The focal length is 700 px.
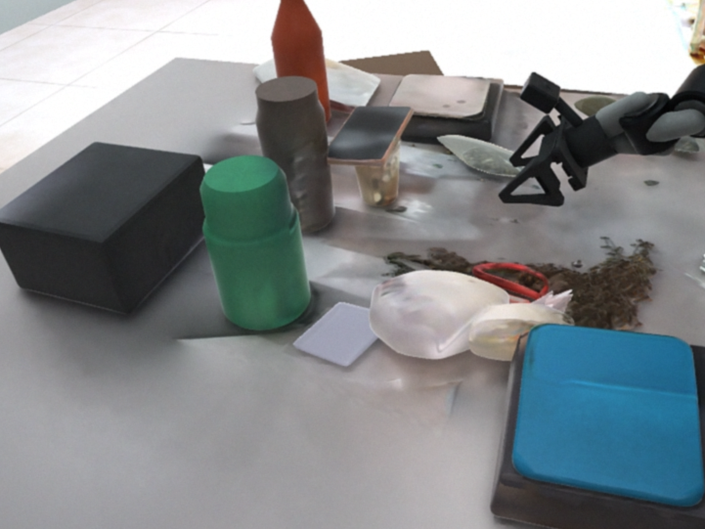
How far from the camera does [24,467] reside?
25.71 inches

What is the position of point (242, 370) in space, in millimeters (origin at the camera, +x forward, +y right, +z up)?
(734, -116, -111)

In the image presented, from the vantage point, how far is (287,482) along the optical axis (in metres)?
0.619

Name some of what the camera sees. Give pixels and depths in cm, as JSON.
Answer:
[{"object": "white plastic sack", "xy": [429, 307], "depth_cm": 68.8}, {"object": "black box", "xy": [74, 230], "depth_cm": 77.2}, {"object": "green flask", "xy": [274, 252], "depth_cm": 72.3}, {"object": "pale green bag", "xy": [490, 154], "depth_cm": 99.9}]

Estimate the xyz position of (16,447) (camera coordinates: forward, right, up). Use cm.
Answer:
(67.4, -32.6, -17.7)

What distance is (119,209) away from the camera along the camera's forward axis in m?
0.798

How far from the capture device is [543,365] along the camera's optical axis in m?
0.628

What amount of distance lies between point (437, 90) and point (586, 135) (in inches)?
14.19

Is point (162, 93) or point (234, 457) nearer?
point (234, 457)

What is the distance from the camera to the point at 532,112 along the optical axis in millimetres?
1161

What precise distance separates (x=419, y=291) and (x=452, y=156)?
416mm

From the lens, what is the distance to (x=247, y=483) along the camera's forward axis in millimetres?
621

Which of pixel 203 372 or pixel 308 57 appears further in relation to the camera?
pixel 308 57

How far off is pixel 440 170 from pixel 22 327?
60.2 cm

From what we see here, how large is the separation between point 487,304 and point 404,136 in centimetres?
50.0

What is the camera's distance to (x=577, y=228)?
2.923 feet

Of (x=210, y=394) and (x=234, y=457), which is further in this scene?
(x=210, y=394)

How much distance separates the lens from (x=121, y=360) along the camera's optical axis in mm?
760
